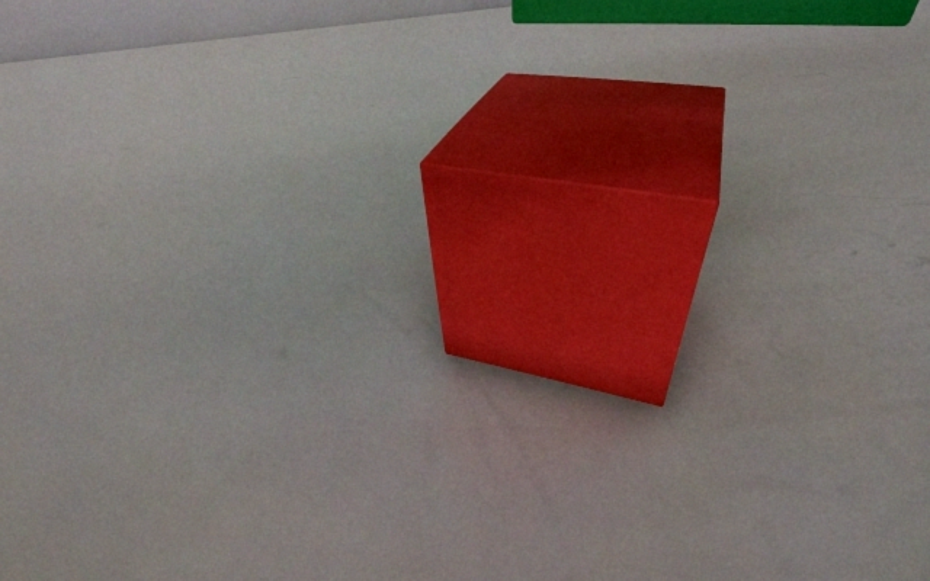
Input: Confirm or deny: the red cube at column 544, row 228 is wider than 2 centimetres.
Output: yes
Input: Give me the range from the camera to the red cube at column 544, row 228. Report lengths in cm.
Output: around 9.3 centimetres
